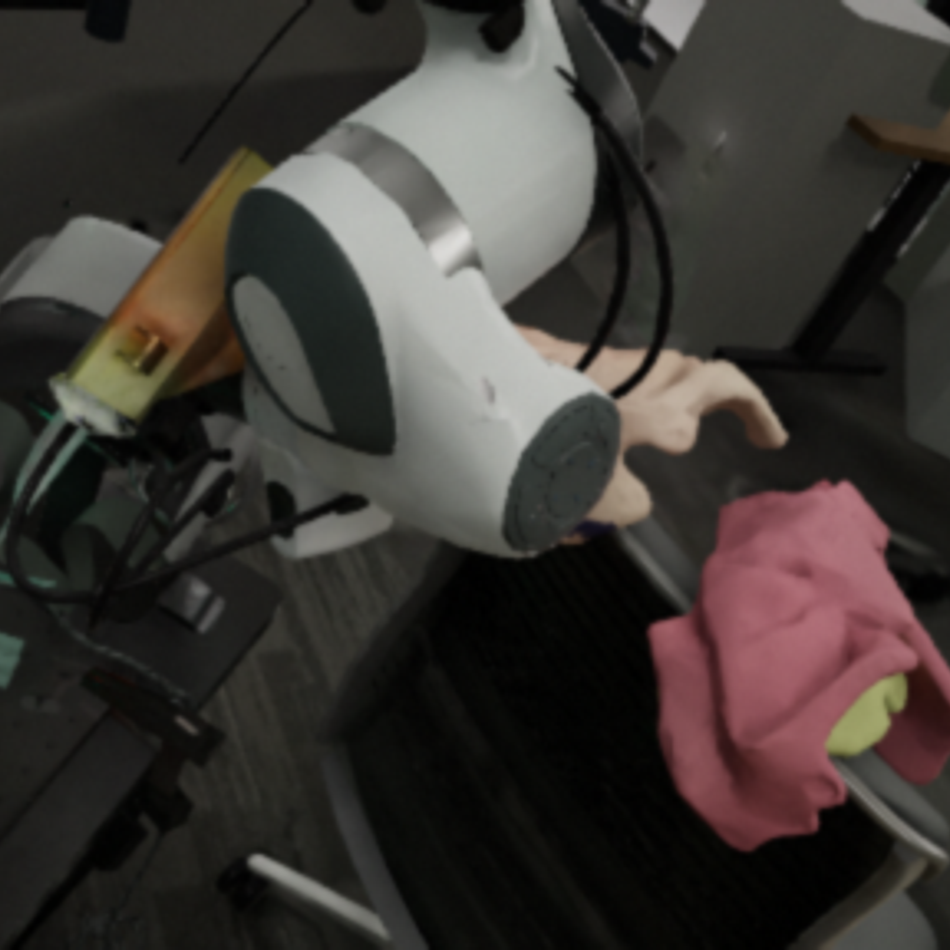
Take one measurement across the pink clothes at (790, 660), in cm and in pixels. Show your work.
Actual span ≈ 13.8 cm
Edge pixels: (657, 727), (907, 603)
Span in the image = sqrt((907 - 657)^2 + (727 - 603)^2) = 279 px
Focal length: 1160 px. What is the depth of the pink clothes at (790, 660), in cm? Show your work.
Depth = focal length * actual span / span in the image = 1160 * 13.8 / 279 = 57.4 cm
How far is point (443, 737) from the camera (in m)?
1.07
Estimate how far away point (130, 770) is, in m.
0.77
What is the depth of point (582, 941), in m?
0.96
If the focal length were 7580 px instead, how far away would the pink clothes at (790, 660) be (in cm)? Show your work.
Depth = focal length * actual span / span in the image = 7580 * 13.8 / 279 = 374.9 cm
